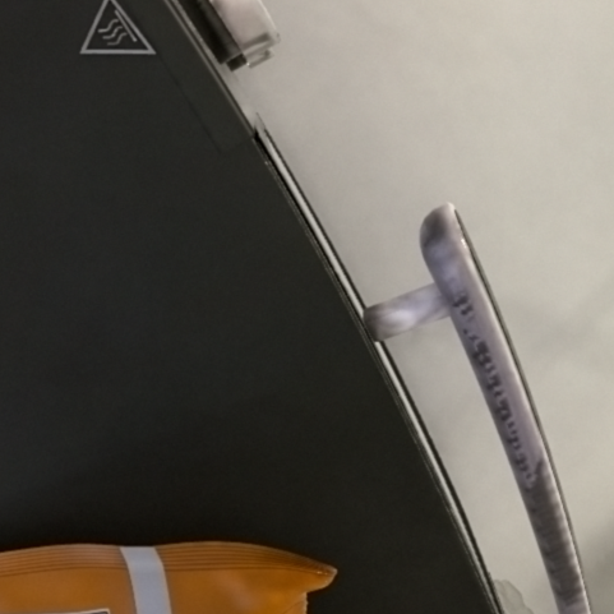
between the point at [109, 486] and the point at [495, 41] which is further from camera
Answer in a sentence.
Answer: In this photo, of the point at [109, 486] and the point at [495, 41], the more distant one is the point at [495, 41].
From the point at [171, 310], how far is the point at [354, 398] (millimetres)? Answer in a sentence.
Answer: From the point at [171, 310] to the point at [354, 398] it is 55 millimetres.
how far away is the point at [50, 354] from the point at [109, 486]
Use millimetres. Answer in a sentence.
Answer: From the point at [109, 486] to the point at [50, 354] it is 43 millimetres.
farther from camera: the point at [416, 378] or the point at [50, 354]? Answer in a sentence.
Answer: Of the point at [416, 378] and the point at [50, 354], the one sitting further away is the point at [416, 378].
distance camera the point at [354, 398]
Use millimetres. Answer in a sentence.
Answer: The camera's distance to the point at [354, 398] comes out to 178 millimetres.
